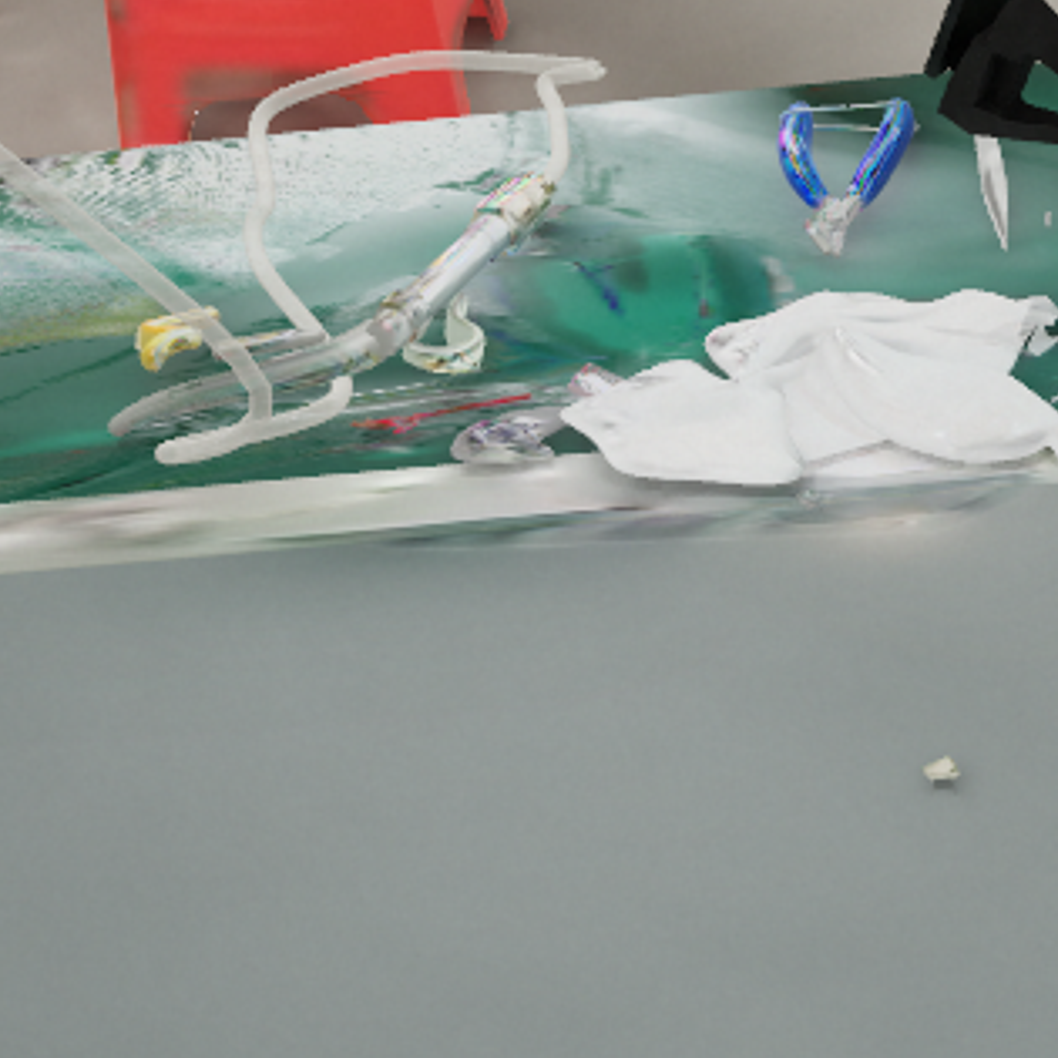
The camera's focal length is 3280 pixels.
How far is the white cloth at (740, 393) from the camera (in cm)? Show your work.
Real size ≈ 18.2 cm
Edges: (561, 411), (1010, 367)
Size in pixels = √((1010 - 561)² + (411 - 367)²) = 451 px
Depth = focal length · real size / size in pixels = 3280 · 18.2 / 451 = 132.4 cm
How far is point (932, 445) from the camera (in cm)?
127.1
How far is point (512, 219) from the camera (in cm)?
142.6
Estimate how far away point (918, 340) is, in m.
1.334
